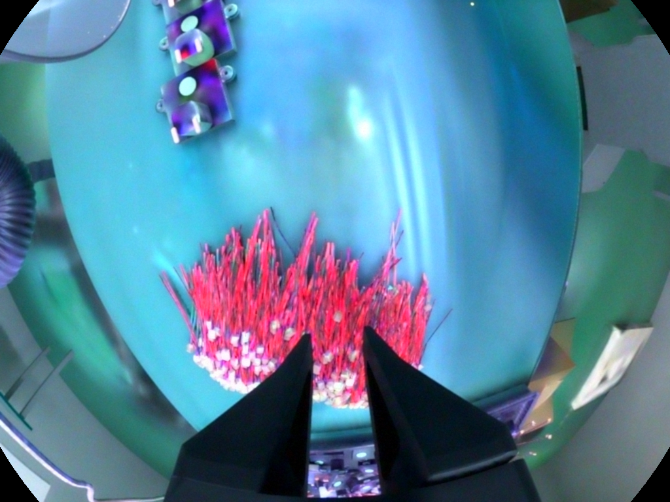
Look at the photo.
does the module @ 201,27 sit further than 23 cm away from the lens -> No
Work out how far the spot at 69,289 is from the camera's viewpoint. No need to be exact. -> 98 cm
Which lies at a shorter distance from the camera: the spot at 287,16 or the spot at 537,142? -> The spot at 287,16
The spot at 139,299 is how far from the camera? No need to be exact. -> 16 cm
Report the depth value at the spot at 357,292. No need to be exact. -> 15 cm
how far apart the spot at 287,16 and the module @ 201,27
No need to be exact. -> 5 cm
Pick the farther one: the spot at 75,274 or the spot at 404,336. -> The spot at 75,274
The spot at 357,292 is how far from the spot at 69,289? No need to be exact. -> 176 cm
